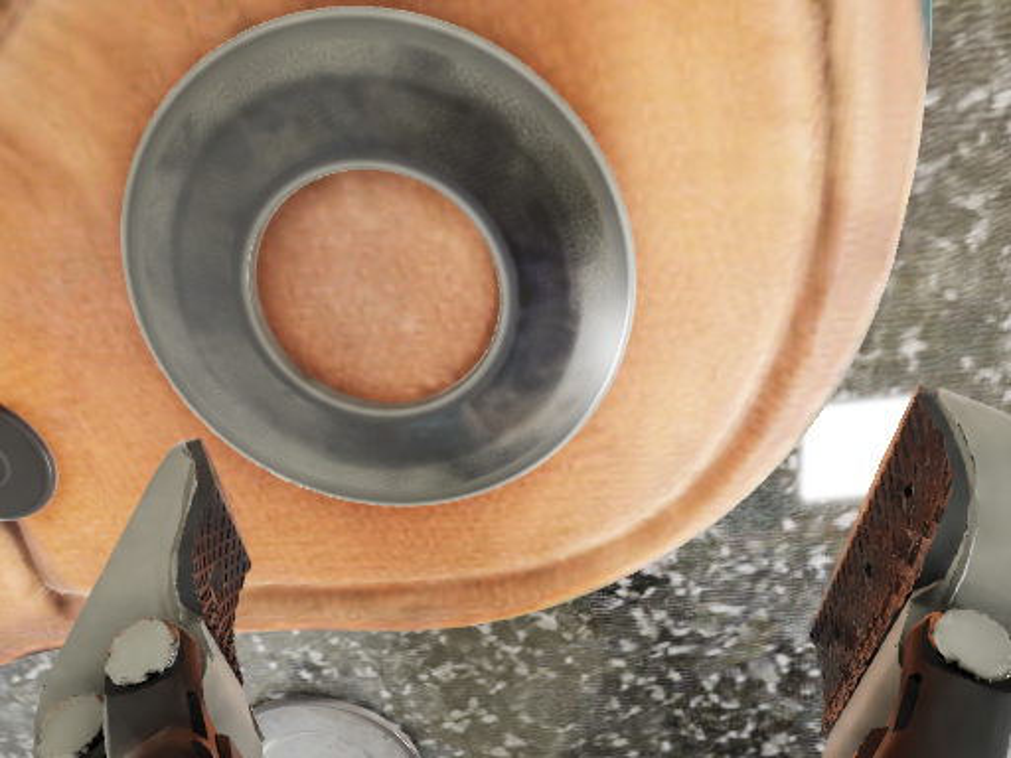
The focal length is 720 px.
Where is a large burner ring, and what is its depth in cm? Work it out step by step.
Location: (567, 352)
Endpoints: (122, 255), (635, 255)
Apparent size = 635 − 122 = 513 px
True size ≈ 13.4 cm
Distance from the camera = focal length × true size ÷ apparent size = 720 × 13.4 ÷ 513 = 18.8 cm
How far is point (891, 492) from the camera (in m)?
0.10
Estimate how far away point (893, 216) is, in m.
0.18
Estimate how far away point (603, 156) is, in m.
0.17
